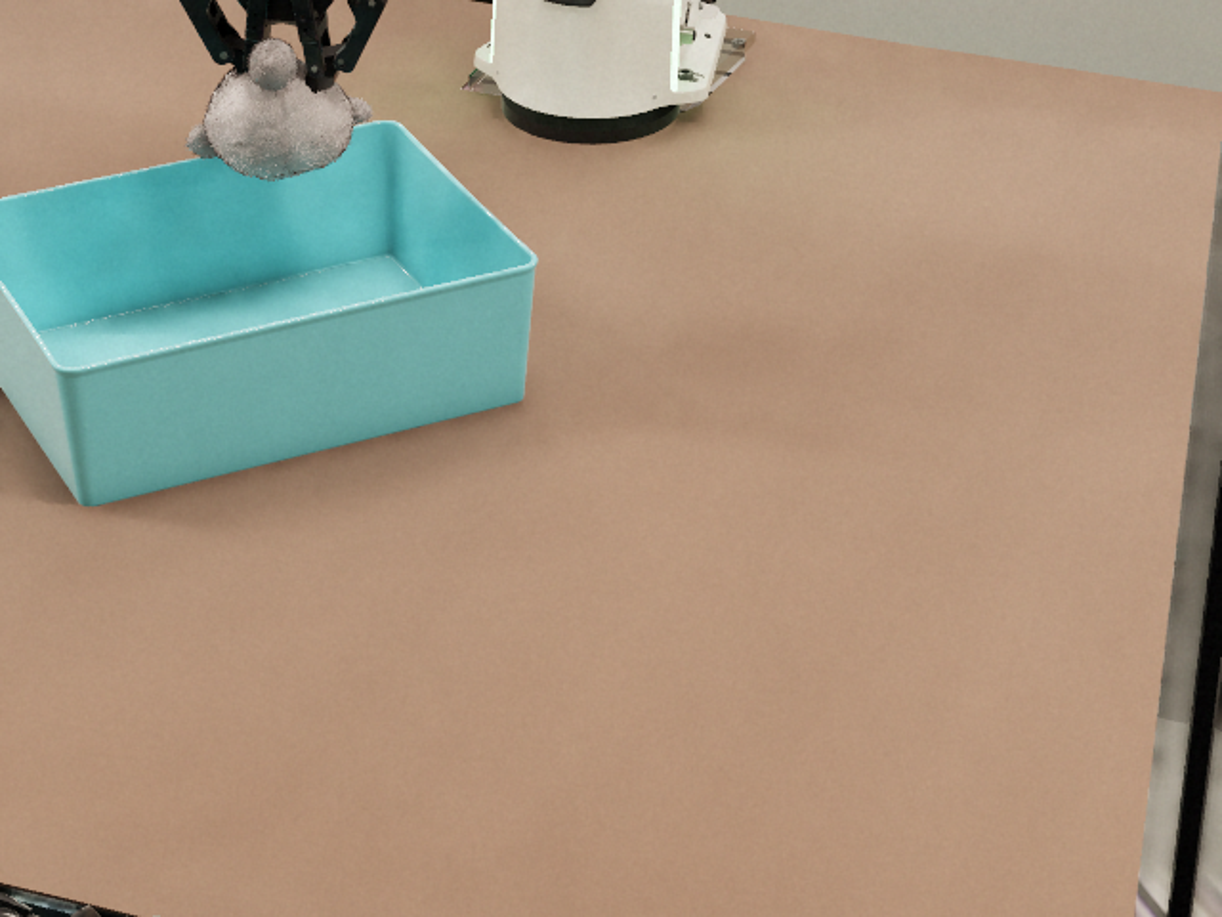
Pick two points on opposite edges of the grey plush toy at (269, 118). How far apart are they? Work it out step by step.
Actual span ≈ 8.8 cm
Edge pixels: (219, 82), (329, 162)
Span in the image = √((329 − 219)² + (162 − 82)²) = 136 px
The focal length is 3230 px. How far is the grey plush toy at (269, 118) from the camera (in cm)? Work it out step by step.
Depth = focal length × actual span ÷ span in the image = 3230 × 8.8 ÷ 136 = 209.0 cm
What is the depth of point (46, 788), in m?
1.747
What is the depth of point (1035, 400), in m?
2.107
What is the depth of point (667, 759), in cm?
177.1
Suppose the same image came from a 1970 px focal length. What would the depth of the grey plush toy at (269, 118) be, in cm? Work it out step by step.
Depth = focal length × actual span ÷ span in the image = 1970 × 8.8 ÷ 136 = 127.5 cm
